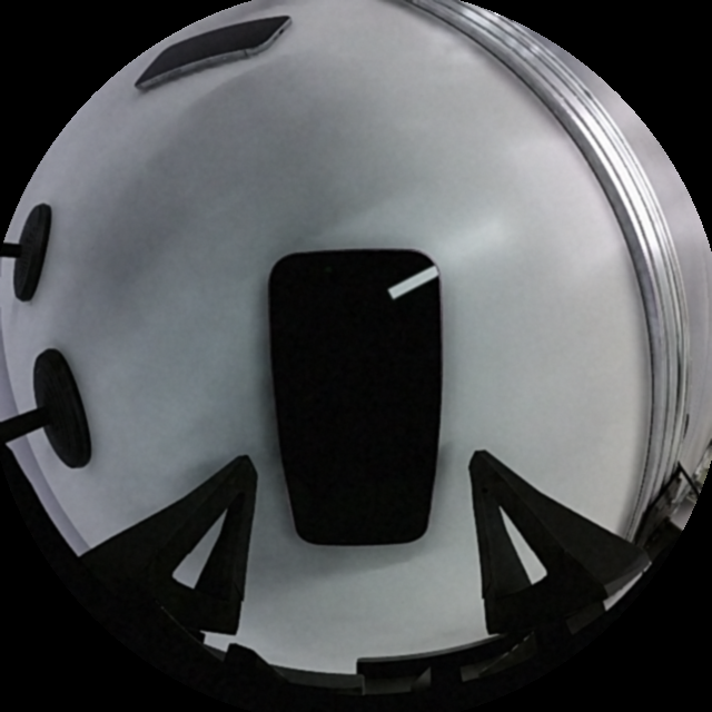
The distance of the black phone stand @ (76,417) from the spot at (141,365) is about 0.103 m.
Of the spot at (141,365) and the spot at (455,599), the camera is farther from the spot at (455,599).
The distance from the spot at (455,599) to the spot at (386,480) is 0.169 m.
From the lens, the black phone stand @ (76,417) is about 0.107 m away.
In this image, the depth of the spot at (105,323) is roughly 0.108 m.
The spot at (368,199) sits 0.099 m from the camera.
